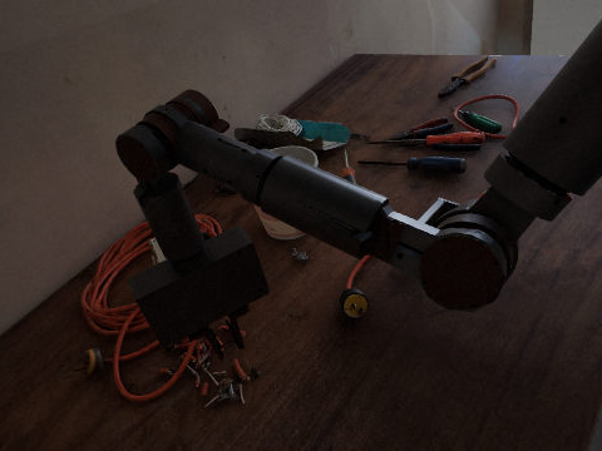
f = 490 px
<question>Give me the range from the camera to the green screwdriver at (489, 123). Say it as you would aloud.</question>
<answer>Ninety-nine centimetres.</answer>
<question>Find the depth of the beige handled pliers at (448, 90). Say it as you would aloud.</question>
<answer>One hundred fifteen centimetres.</answer>
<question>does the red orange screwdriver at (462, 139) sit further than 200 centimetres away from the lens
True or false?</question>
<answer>False.</answer>
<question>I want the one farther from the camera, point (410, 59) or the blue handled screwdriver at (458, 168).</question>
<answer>Point (410, 59).</answer>
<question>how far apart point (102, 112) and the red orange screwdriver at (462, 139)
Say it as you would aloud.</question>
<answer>Sixty-eight centimetres.</answer>
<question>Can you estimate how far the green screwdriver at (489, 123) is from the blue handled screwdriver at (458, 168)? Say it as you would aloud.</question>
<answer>Seventeen centimetres.</answer>
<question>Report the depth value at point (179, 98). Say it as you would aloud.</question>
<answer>Fifty centimetres.</answer>
